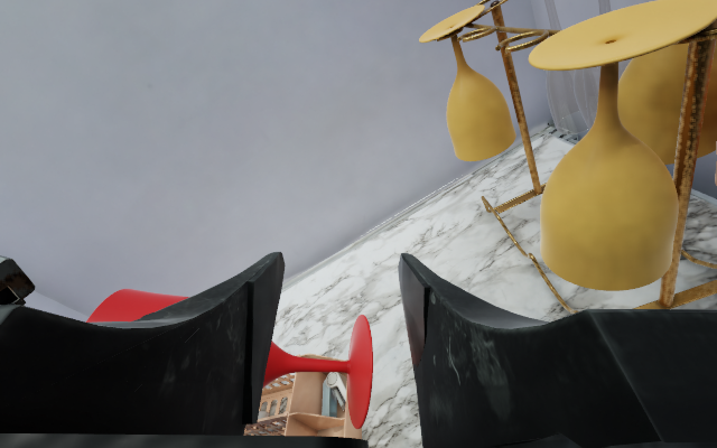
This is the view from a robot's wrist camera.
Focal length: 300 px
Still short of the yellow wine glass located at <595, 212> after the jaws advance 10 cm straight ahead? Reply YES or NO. NO
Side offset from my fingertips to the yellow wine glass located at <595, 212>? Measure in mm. right: 160 mm
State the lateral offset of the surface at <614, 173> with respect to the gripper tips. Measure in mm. right: 164 mm
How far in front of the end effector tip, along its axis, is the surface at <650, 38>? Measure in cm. 7.6 cm
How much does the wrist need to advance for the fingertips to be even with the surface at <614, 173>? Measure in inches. 2.4 in
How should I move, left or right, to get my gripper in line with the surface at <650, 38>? right
